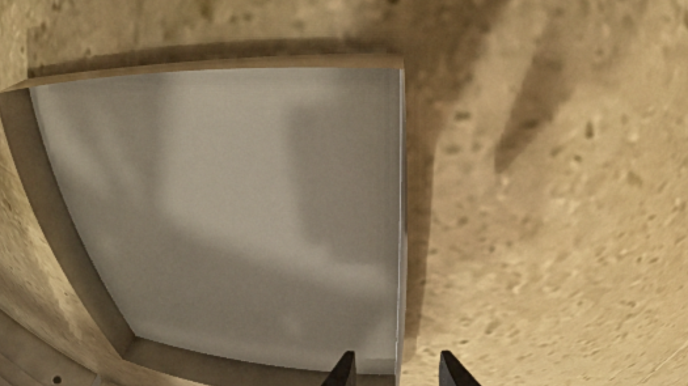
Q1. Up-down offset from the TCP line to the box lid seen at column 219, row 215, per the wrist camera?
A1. Up: 3.7 cm

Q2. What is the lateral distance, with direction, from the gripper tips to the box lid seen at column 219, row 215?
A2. Left: 8.1 cm

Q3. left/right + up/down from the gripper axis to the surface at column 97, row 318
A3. Left: 19.7 cm and down: 5.0 cm

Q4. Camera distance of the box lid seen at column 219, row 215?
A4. ~16.1 cm

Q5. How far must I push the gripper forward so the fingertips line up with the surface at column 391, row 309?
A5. ~5.8 cm

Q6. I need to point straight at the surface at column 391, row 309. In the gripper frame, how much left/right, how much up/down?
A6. Left: 0.2 cm and down: 1.9 cm

